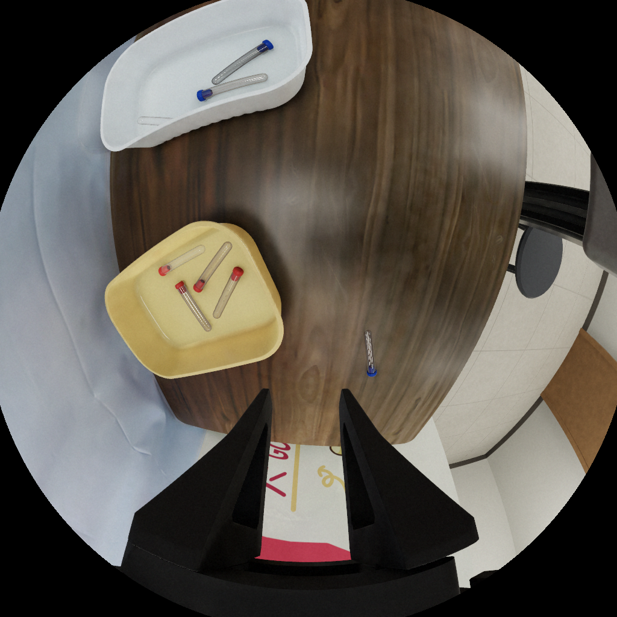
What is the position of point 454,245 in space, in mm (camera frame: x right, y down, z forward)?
(182, -79, 229)

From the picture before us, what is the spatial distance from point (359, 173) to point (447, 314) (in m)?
0.22

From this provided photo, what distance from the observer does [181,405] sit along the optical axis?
41.8 centimetres

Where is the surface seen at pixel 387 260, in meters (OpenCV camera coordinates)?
(0.092, -0.056, 0.246)

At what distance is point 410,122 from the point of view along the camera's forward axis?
0.543 feet

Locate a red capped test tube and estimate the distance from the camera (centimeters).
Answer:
(166, 267), 24.7 centimeters

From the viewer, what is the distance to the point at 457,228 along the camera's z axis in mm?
219

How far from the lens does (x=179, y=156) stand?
7.56 inches

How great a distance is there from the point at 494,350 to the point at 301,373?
5.426ft

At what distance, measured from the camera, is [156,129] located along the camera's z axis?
125 millimetres

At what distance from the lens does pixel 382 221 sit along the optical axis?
0.23 metres

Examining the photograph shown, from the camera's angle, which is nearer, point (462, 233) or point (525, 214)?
point (462, 233)

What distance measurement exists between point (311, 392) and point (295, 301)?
0.17 m

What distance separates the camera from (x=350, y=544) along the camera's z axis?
0.05 metres

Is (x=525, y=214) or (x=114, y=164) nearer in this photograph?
(x=114, y=164)

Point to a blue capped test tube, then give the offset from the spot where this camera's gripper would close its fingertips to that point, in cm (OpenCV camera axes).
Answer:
[244,82], offset (-6.6, -28.1, 4.5)

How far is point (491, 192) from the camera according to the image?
189 millimetres

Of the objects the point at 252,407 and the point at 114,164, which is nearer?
the point at 252,407

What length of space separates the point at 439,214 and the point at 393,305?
0.424 feet
